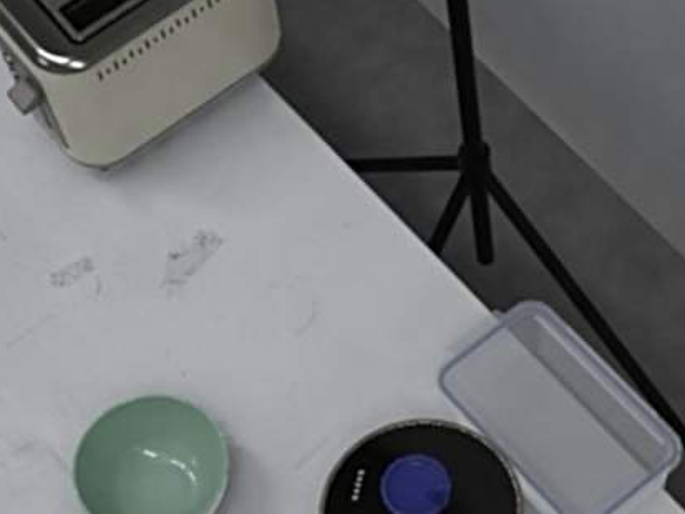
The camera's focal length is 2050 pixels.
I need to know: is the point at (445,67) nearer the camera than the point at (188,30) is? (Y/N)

N.

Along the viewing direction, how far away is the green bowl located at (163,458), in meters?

1.74 m.

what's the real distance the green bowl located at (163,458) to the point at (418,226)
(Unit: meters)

1.02 m.

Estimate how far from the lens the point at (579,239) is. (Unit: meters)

2.67 m.

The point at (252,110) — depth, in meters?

1.92 m.

